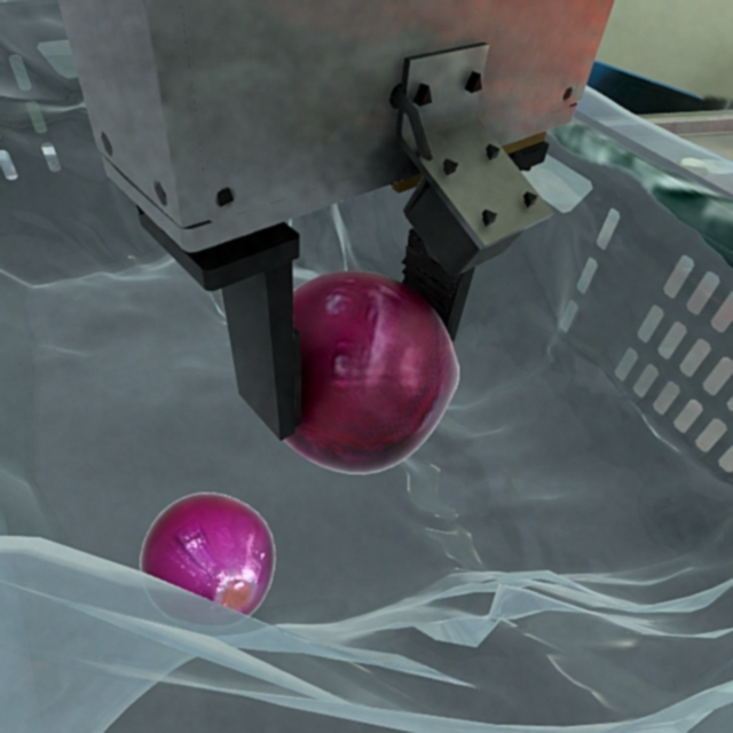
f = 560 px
<question>Between the spot at pixel (223, 123) and the slotted plastic crate at pixel (675, 189), which is at greater depth?</question>
<answer>The slotted plastic crate at pixel (675, 189) is the more distant one.</answer>
<question>From where the camera stands, is the spot at pixel (188, 567) or the spot at pixel (252, 103) closer?</question>
<answer>The spot at pixel (252, 103), it seems.</answer>
<question>Is the separation between the spot at pixel (141, 81) and the camera under 0.065 metres? Yes or no?</question>
<answer>no</answer>
